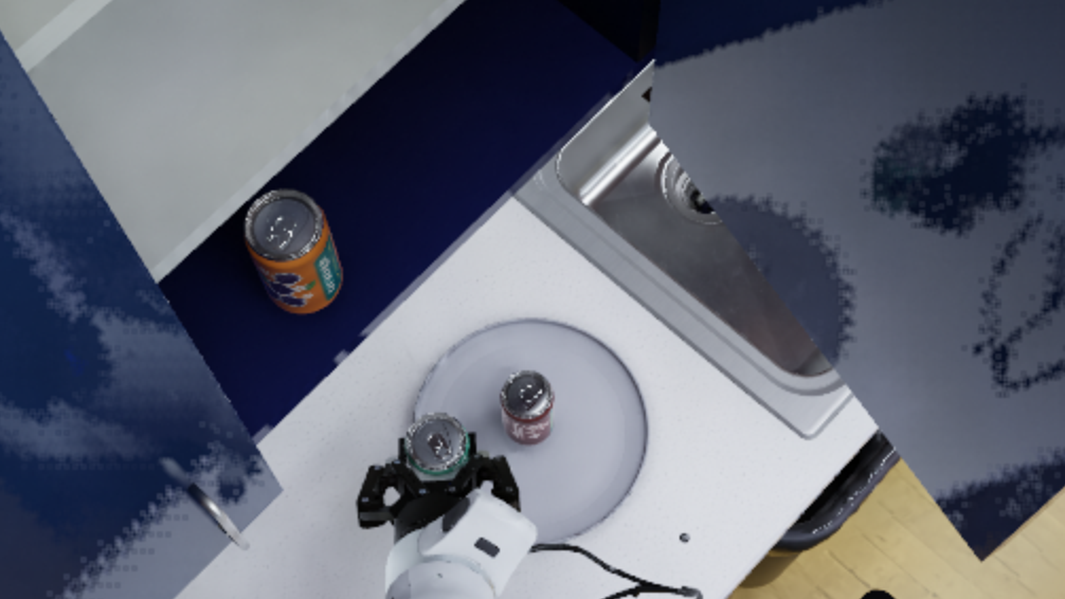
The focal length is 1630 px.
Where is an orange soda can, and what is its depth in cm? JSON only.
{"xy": [284, 236], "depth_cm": 110.9}
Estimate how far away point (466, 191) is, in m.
1.23
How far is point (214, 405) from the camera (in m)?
1.01
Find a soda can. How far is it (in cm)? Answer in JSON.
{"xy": [526, 401], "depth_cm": 173.5}
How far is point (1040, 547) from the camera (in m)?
2.63
